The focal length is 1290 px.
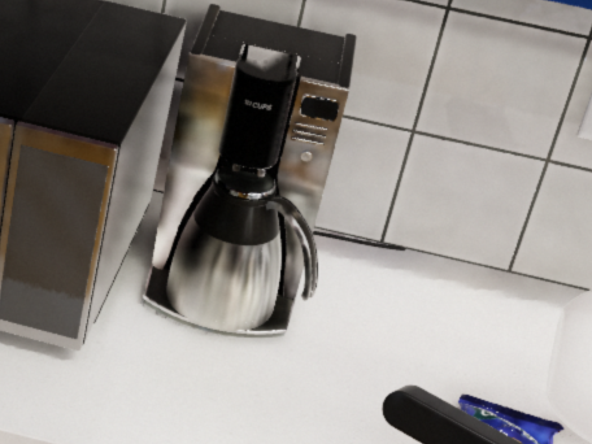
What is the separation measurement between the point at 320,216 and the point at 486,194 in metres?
0.257

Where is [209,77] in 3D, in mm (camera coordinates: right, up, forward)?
(-112, 188, 1673)

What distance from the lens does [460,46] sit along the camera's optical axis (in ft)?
6.218

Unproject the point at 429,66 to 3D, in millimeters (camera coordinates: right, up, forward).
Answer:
(193, 227, 1916)

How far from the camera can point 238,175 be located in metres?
1.722

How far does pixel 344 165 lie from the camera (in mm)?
2009

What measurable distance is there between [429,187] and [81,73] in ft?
2.064

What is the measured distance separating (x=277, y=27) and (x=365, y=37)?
15.7 centimetres

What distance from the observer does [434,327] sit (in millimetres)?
1902

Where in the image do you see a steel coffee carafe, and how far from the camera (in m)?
(222,296), 1.731 m

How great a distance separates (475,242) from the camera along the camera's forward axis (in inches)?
80.93

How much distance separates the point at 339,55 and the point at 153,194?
44.4 cm

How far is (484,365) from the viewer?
184.9cm

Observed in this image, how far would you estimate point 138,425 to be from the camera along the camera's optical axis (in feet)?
5.185

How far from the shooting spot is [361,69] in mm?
1926
